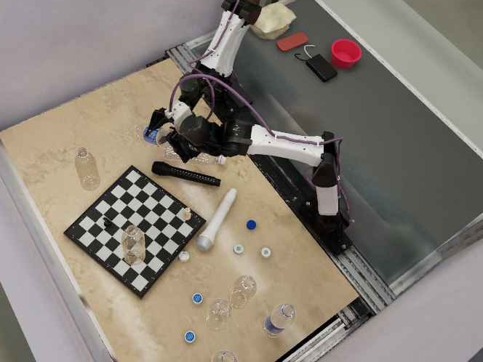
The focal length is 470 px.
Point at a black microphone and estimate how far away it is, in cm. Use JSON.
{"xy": [167, 169], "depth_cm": 154.4}
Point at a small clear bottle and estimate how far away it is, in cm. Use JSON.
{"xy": [215, 310], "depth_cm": 119.7}
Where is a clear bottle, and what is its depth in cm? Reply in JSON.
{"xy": [278, 321], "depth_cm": 118.8}
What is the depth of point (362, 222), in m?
1.542
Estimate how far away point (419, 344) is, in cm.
63.3
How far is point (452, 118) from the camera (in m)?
1.847
